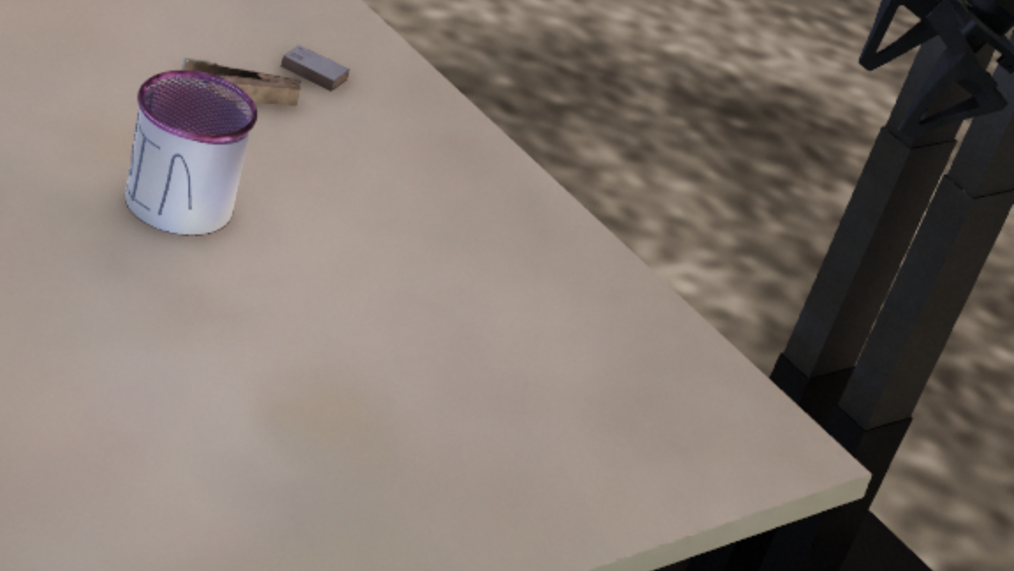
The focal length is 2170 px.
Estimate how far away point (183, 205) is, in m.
1.626
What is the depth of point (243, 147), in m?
1.626
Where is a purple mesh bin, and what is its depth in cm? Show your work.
Position in the image: (176, 131)
Edges: (181, 234), (201, 72)
Size in the image = √((201 - 181)² + (234 - 72)²) = 163 px
Physical size ≈ 12.5 cm
Distance = focal length · physical size / size in the image = 2170 · 12.5 / 163 = 166.4 cm
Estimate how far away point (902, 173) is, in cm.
233.1
